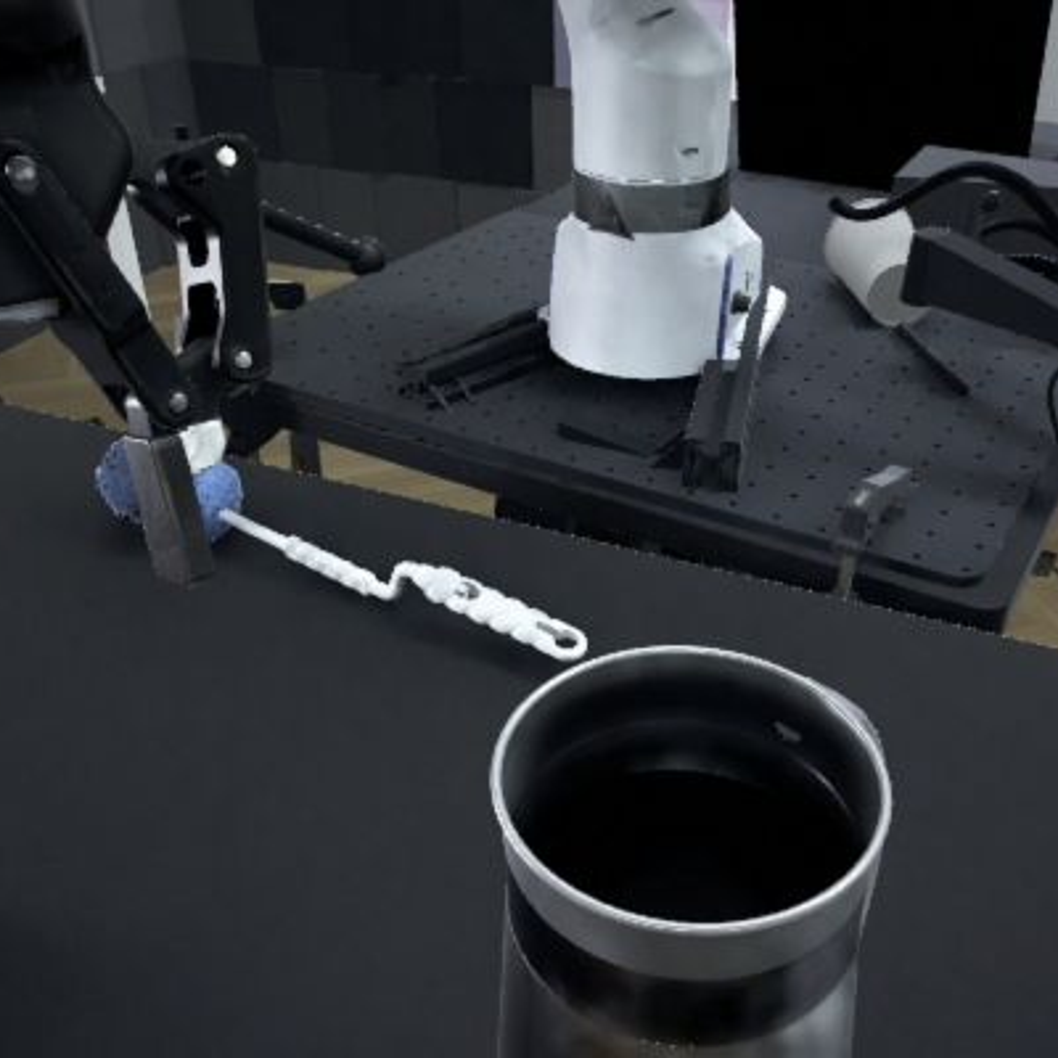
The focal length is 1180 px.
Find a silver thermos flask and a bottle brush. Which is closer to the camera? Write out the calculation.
Silver thermos flask: pixel (649, 821), depth ≈ 30.8 cm
Bottle brush: pixel (218, 519), depth ≈ 72.3 cm
Depths: 30.8 < 72.3
Closer to the camera: silver thermos flask
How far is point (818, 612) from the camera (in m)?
0.673
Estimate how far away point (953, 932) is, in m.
0.485
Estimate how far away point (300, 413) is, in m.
0.921
